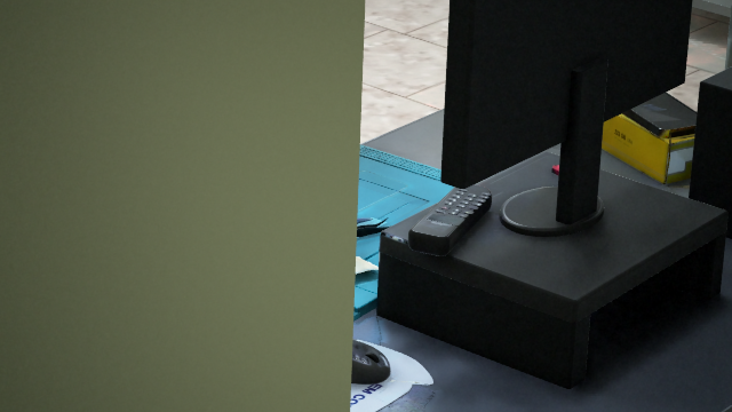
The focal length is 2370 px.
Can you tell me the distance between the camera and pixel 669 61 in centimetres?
280.5

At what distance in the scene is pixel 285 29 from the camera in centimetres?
160.8

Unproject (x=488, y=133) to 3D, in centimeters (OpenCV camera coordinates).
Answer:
(13.2, -7.8, 254.2)

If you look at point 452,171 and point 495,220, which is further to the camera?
point 495,220

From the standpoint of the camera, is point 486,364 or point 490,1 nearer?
point 490,1

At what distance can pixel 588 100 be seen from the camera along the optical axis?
266.1cm

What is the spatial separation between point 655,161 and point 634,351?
0.505 metres

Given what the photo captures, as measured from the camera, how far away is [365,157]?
316.2 centimetres

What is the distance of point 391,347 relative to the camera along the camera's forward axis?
8.758 feet

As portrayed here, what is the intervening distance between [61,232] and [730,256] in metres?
1.294

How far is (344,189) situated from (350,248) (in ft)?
0.141

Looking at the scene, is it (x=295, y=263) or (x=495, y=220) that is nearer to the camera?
(x=295, y=263)

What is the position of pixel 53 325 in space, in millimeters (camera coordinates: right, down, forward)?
(-246, 94, 1865)

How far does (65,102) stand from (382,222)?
3.976 feet

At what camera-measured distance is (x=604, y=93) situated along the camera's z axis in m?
2.684

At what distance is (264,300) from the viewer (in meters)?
1.700

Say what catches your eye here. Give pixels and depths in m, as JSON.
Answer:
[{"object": "black cordless phone", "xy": [437, 232], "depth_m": 2.639}, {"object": "black monitor", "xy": [591, 60], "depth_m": 2.665}]

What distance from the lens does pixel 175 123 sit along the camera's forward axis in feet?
5.595
